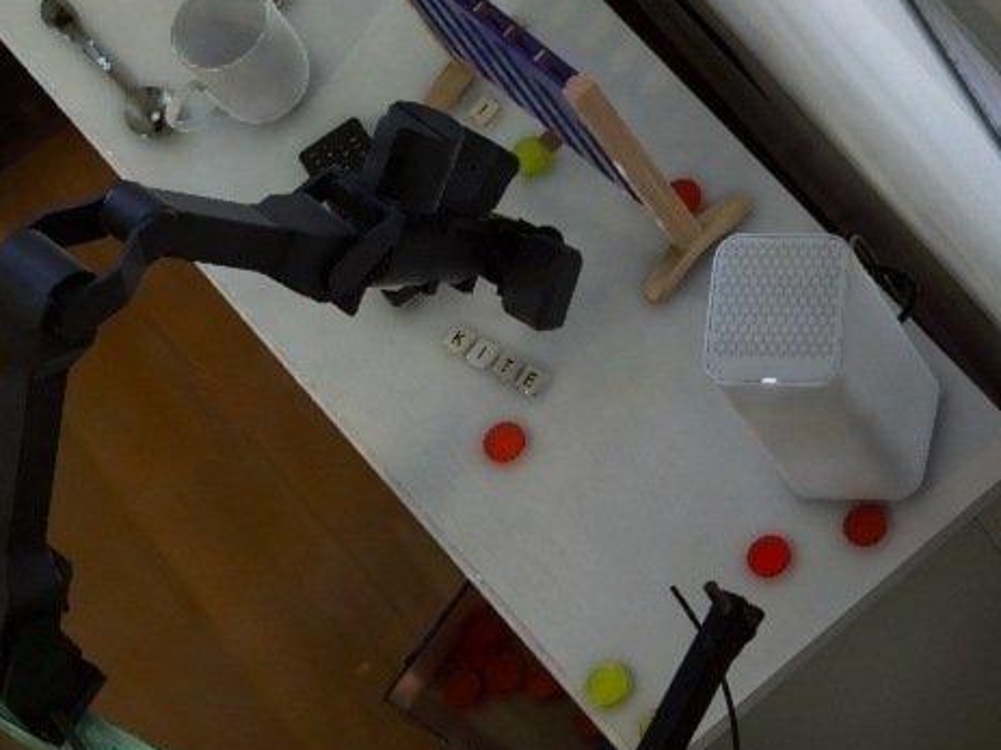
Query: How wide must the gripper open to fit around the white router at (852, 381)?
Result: 0.13 m
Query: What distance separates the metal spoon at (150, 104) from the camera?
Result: 4.77 m
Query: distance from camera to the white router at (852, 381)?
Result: 4.20 m
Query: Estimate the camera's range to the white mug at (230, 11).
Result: 4.71 m
